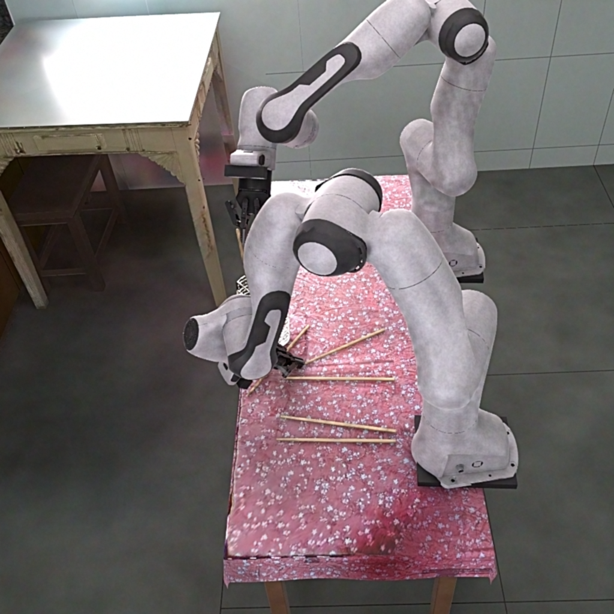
Looking through the camera, the wooden chopstick at x=342, y=441 is about 1.56 m away.
From the viewpoint of this photo, point x=255, y=292 is 1.29 m away.
Given point x=252, y=159 and point x=413, y=196, the farther one from the lens is point x=413, y=196.
